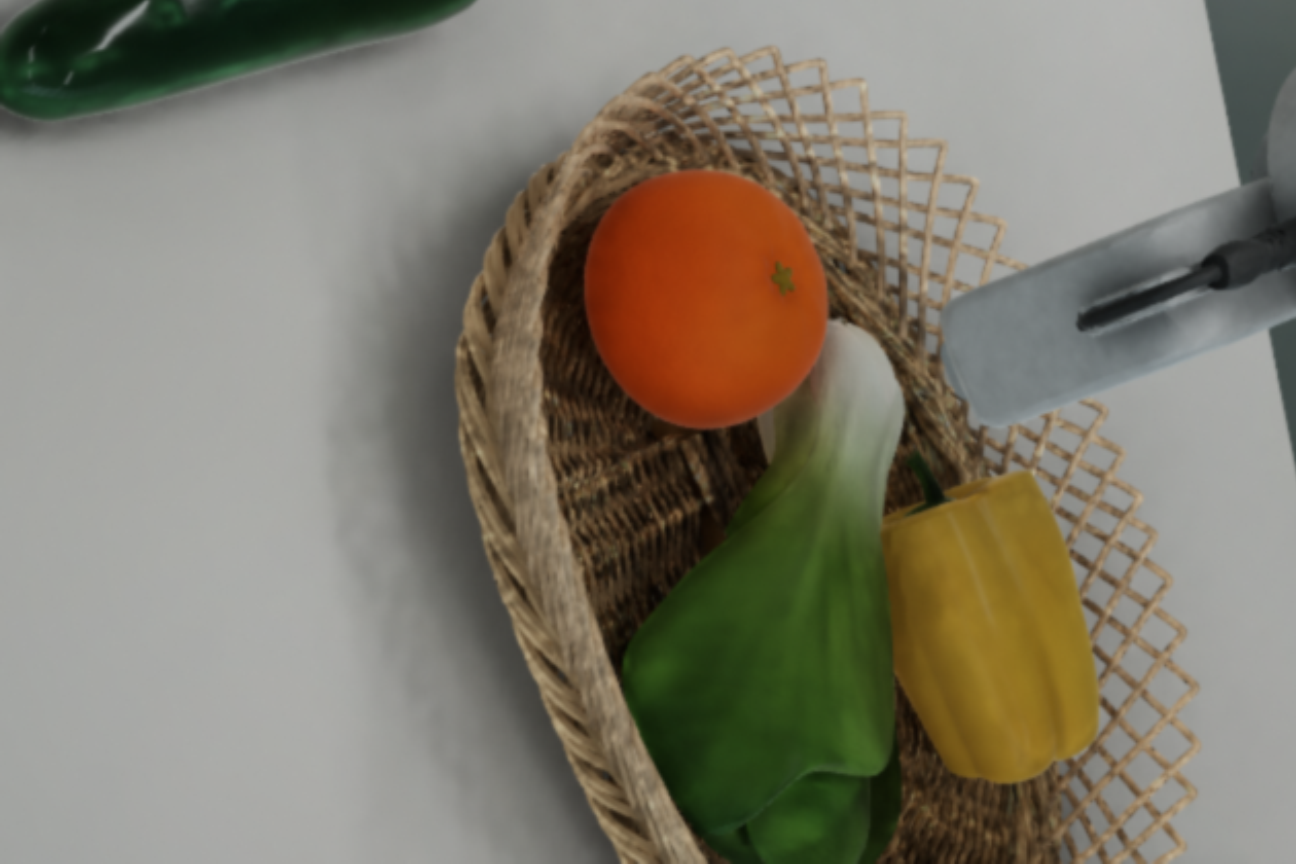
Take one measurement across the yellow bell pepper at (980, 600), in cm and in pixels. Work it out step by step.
True size ≈ 9.6 cm
Edge pixels: (955, 487), (1020, 781)
Apparent size = √((1020 - 955)² + (781 - 487)²) = 301 px
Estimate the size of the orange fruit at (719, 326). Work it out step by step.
True size ≈ 7.7 cm
Edge pixels: (646, 179), (763, 413)
Apparent size = √((763 - 646)² + (413 - 179)²) = 262 px
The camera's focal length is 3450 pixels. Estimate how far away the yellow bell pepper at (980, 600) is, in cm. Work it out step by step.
Depth = focal length · true size / apparent size = 3450 · 9.6 / 301 = 110.0 cm
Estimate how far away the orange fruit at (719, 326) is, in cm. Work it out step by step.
Depth = focal length · true size / apparent size = 3450 · 7.7 / 262 = 101.4 cm
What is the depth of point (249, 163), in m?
0.981
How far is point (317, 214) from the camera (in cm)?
99.2
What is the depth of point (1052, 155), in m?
1.227
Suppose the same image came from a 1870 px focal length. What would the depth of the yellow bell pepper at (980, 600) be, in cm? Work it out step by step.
Depth = focal length · true size / apparent size = 1870 · 9.6 / 301 = 59.6 cm
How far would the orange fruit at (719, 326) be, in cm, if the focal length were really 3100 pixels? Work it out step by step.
Depth = focal length · true size / apparent size = 3100 · 7.7 / 262 = 91.1 cm
